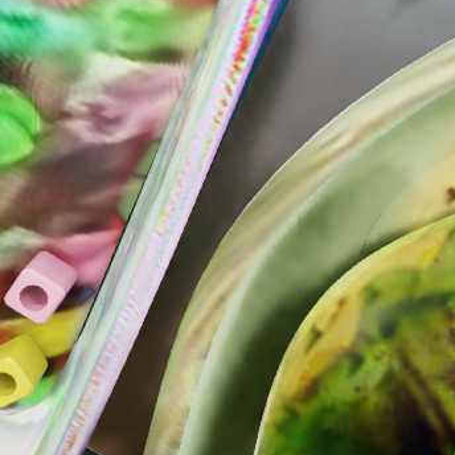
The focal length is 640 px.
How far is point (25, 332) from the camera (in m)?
0.158
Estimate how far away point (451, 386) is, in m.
0.155
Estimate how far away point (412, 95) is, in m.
0.119
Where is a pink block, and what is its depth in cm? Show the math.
Pixel: (48, 290)
Edge pixels: (22, 314), (60, 259)
Size in pixels = sqrt((60 - 22)^2 + (314 - 259)^2) = 67 px
Physical size ≈ 1.5 cm
Depth = focal length * physical size / size in pixels = 640 * 1.5 / 67 = 14.3 cm
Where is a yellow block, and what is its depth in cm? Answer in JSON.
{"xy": [11, 384], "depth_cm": 15.4}
